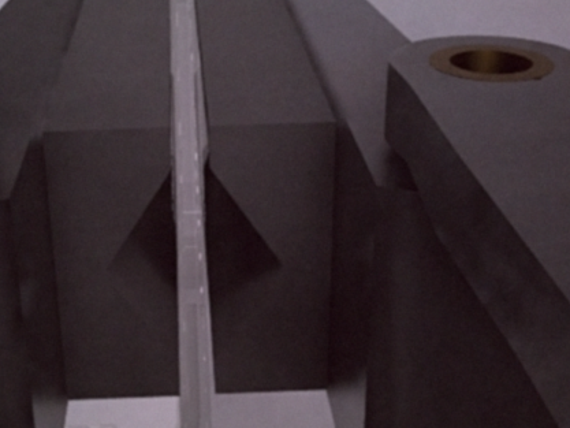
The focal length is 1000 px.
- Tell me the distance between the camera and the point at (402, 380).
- Approximately 0.052 m.
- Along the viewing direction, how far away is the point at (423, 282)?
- Approximately 0.049 m.
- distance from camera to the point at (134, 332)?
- Approximately 0.064 m.
